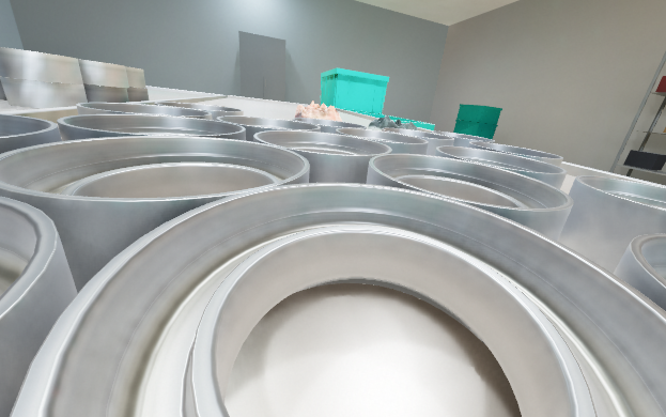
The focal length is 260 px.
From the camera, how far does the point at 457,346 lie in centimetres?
6.1

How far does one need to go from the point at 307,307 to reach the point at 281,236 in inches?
0.87

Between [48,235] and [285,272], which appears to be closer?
[48,235]

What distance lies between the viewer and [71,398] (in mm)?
21

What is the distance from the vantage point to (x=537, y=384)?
3.6 cm

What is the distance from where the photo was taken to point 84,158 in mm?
86

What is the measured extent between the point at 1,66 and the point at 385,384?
519mm

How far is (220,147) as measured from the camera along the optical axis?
0.111 m

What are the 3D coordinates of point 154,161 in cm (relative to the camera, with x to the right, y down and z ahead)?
(-6.5, -1.8, 10.3)

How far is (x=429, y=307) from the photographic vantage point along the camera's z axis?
73 millimetres

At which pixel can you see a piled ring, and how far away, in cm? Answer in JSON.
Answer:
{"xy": [92, 76], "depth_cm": 40.5}

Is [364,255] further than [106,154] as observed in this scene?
No

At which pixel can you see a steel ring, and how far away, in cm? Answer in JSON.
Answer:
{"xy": [132, 335], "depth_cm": 3.2}

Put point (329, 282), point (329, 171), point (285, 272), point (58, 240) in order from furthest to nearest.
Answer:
point (329, 171), point (329, 282), point (285, 272), point (58, 240)

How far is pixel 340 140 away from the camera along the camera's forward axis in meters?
0.165

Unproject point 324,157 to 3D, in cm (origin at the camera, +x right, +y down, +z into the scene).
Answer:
(-0.2, -2.1, 10.3)

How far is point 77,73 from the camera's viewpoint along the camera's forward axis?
37.4 centimetres

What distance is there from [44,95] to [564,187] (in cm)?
60.5

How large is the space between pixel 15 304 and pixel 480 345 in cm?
7.8
